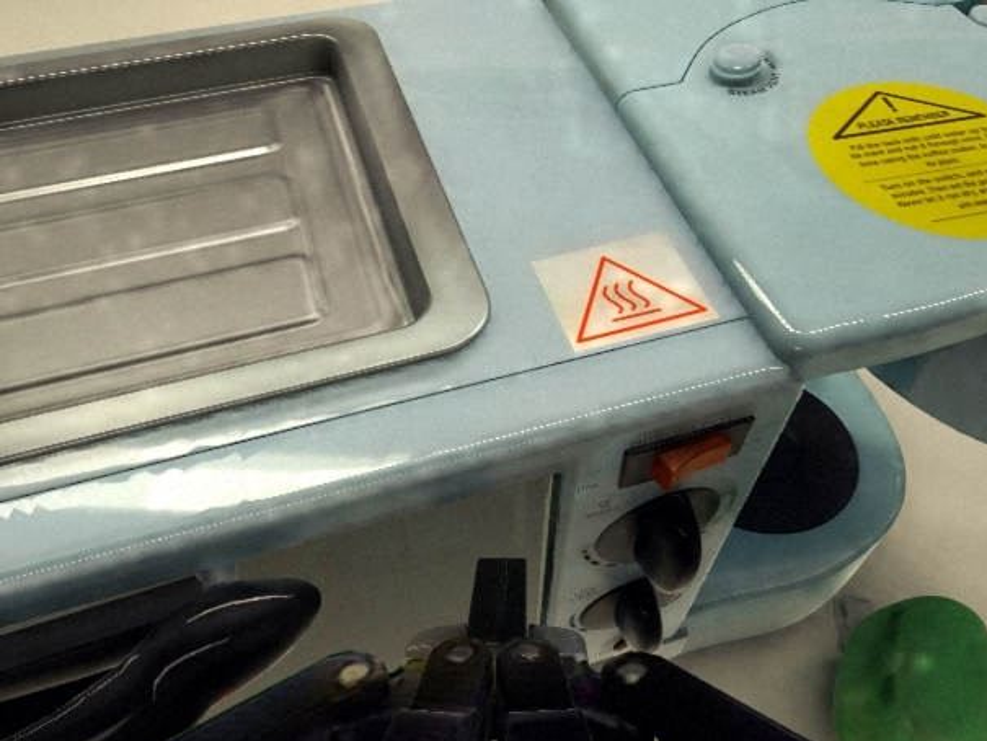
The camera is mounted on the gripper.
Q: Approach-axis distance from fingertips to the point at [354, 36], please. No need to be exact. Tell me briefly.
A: Looks like 9 cm.
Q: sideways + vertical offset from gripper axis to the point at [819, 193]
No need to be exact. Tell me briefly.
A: 8 cm to the right and 9 cm up.
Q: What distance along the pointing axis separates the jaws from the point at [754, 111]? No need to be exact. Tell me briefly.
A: Around 5 cm to go.
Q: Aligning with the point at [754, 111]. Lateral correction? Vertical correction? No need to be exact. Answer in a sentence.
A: You'd go 7 cm to the right and 12 cm up.
